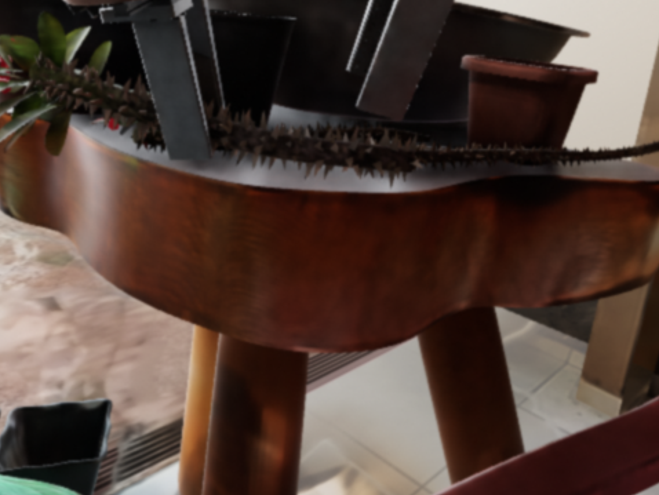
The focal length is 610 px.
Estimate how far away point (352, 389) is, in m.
1.596
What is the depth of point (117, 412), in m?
1.448
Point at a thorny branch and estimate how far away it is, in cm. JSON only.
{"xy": [69, 80], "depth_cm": 35.8}
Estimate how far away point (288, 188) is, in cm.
47.5
